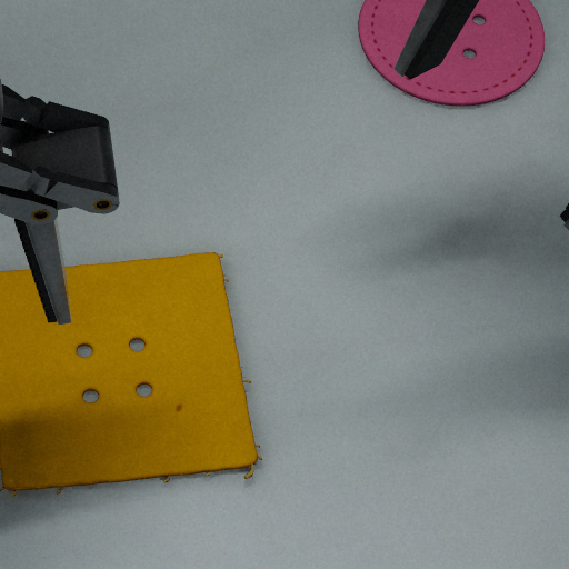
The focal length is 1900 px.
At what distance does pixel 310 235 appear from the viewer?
766 mm

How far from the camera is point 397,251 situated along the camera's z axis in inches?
30.09

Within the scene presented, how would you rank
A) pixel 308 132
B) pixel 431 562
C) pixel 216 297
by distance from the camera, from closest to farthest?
pixel 431 562 → pixel 216 297 → pixel 308 132

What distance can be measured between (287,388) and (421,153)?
128 millimetres

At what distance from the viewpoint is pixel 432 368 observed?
0.735 meters

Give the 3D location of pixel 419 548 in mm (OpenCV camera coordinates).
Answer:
(49, 96, 692)

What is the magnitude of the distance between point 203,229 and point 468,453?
0.142 m

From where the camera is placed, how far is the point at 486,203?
781 mm

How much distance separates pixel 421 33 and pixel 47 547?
22.6cm

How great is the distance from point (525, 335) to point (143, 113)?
7.26 inches

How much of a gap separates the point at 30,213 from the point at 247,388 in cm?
16.4

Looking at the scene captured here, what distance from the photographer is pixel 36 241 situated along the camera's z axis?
607mm

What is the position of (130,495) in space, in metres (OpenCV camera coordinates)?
(-0.056, 0.077, 0.696)

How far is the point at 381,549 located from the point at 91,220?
181 millimetres

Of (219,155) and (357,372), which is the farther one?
(219,155)

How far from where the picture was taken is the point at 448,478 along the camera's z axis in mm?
709

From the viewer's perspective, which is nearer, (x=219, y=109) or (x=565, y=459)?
(x=565, y=459)

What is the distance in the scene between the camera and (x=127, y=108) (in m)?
0.796

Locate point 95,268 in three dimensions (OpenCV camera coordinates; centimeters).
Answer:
(-7.4, -0.6, 74.7)

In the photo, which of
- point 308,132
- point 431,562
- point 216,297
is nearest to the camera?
point 431,562

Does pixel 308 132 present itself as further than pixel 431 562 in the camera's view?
Yes

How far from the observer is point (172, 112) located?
0.796 m

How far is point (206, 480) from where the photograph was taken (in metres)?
0.702
